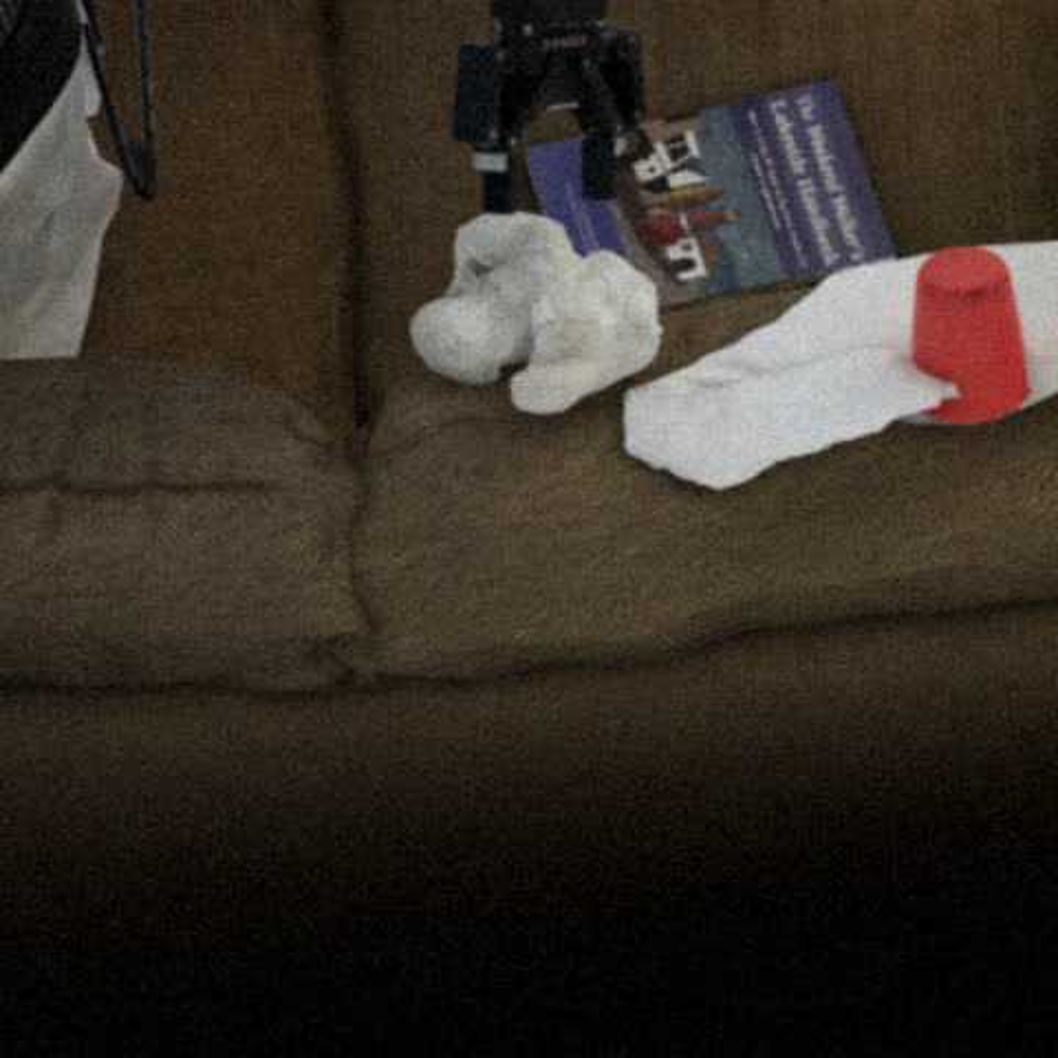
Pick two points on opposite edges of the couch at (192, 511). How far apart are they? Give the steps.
True size ~ 20.0 cm
Endpoints: (192, 365), (192, 681)
Size in pixels = 681 - 365 = 316 px
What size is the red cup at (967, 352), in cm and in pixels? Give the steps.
True size ~ 10.5 cm
Endpoints: (954, 247), (976, 422)
Size in pixels = sqrt((976 - 954)**2 + (422 - 247)**2) = 176 px
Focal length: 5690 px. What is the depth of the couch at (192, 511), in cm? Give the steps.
Distance = focal length * true size / size in pixels = 5690 * 20.0 / 316 = 360.1 cm
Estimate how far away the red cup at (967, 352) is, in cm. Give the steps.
Distance = focal length * true size / size in pixels = 5690 * 10.5 / 176 = 339.5 cm
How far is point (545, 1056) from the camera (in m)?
3.806
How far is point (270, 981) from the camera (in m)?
3.683
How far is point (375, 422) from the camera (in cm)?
343.8
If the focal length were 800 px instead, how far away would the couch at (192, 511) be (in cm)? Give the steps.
Distance = focal length * true size / size in pixels = 800 * 20.0 / 316 = 50.6 cm
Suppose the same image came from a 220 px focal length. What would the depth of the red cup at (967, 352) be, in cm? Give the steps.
Distance = focal length * true size / size in pixels = 220 * 10.5 / 176 = 13.1 cm
